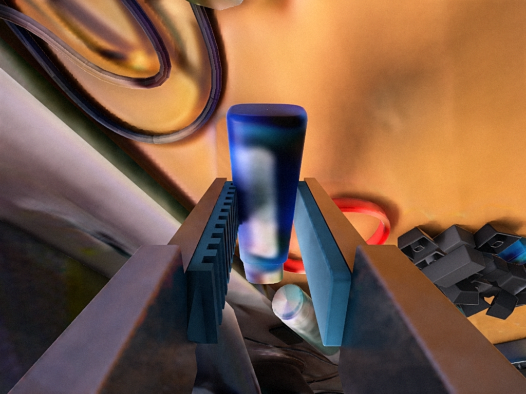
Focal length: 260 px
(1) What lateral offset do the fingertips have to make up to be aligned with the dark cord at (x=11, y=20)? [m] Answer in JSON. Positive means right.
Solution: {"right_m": -0.080}
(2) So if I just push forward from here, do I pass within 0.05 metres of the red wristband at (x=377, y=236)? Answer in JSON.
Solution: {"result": false}
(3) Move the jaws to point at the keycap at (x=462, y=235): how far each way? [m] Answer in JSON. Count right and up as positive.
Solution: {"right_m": 0.120, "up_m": -0.045}
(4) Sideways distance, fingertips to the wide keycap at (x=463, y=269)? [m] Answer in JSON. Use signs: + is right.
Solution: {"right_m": 0.120}
